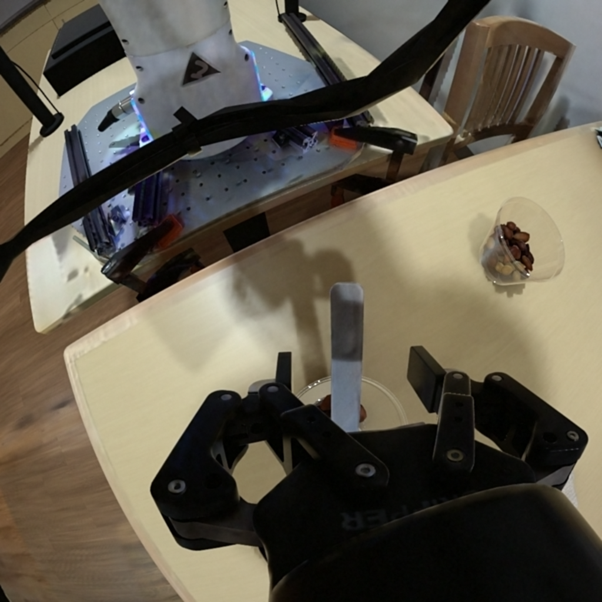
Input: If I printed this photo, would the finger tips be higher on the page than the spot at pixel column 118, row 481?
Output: Yes.
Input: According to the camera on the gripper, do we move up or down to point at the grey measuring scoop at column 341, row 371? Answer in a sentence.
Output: The answer is down.
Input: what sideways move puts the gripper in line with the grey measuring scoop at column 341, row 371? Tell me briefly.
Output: Roughly 0.3 cm to the left.
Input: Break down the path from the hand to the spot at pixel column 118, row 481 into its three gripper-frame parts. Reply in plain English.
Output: Looks like 21.4 cm to the left, 15.9 cm down and 2.2 cm forward.
